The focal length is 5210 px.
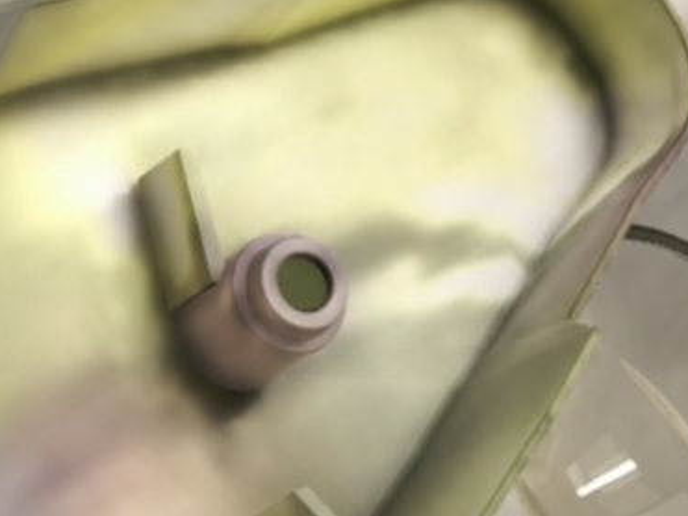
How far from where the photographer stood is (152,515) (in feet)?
1.632

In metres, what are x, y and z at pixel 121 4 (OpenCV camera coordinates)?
(-0.021, -0.024, 0.495)

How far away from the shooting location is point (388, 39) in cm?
53.7

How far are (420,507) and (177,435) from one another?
0.025 metres

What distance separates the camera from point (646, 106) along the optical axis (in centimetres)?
54.5

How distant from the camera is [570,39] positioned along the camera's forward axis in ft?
1.809

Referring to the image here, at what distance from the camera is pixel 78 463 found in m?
0.495

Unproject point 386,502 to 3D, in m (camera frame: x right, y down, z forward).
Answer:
(0.004, 0.024, 0.513)

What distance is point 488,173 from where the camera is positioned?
53.8 centimetres

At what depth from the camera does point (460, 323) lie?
0.528 m

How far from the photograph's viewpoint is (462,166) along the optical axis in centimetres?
53.6

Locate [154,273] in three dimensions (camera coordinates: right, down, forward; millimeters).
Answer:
(-18, 2, 509)

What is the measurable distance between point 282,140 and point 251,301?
0.101 ft

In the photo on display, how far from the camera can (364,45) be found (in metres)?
0.535
